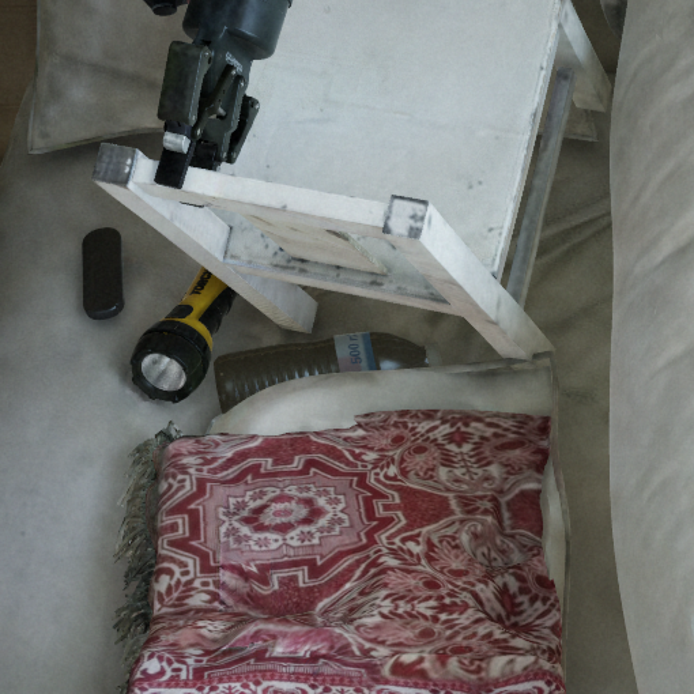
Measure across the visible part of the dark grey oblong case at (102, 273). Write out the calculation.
Real size ≈ 3.9 cm
Edges: (83, 274), (123, 272)
Apparent size = √((123 - 83)² + (274 - 272)²) = 40 px
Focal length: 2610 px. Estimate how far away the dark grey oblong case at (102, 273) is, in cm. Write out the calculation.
Depth = focal length × real size / apparent size = 2610 × 3.9 / 40 = 254.5 cm
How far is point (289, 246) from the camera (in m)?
2.126
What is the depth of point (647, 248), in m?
2.064
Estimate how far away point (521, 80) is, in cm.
217.0
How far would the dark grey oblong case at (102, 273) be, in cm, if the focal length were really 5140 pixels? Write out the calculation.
Depth = focal length × real size / apparent size = 5140 × 3.9 / 40 = 501.1 cm
